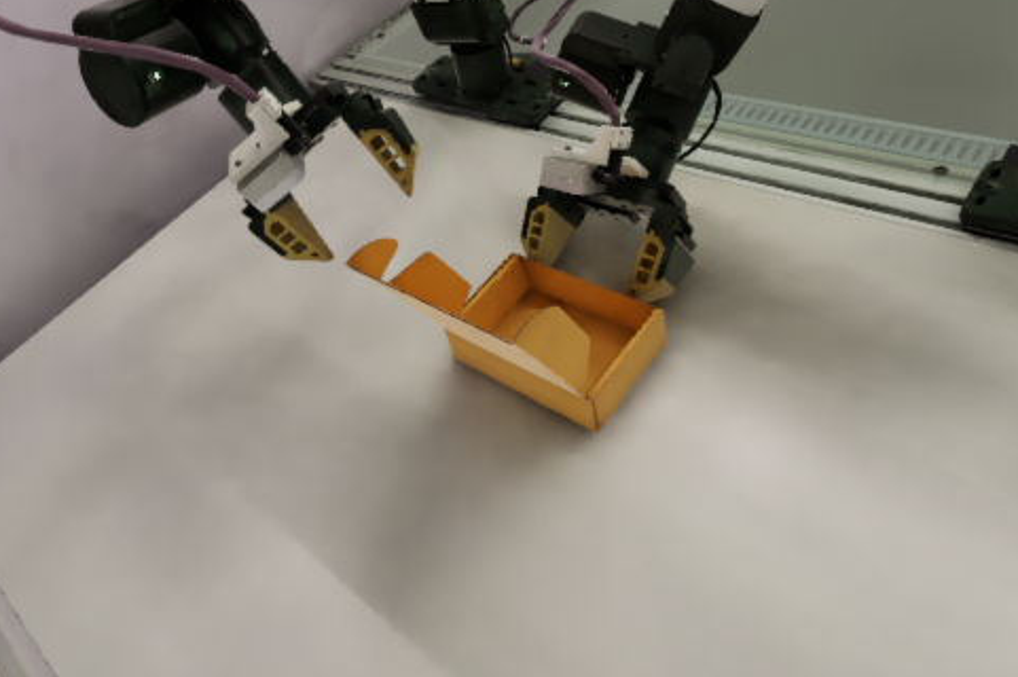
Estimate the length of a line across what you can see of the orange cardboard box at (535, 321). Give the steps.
Actual size ~ 22.5 cm
Edge pixels: (380, 239), (639, 376)
Size in the image = sqrt((639 - 380)**2 + (376 - 239)**2) = 293 px
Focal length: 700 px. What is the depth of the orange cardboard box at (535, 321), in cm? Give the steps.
Distance from the camera = focal length * actual size / size in the image = 700 * 22.5 / 293 = 53.8 cm
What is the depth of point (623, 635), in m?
0.442
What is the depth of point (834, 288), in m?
0.563
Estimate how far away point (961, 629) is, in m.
0.396
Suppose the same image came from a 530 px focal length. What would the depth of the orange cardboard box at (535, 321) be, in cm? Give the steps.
Distance from the camera = focal length * actual size / size in the image = 530 * 22.5 / 293 = 40.7 cm
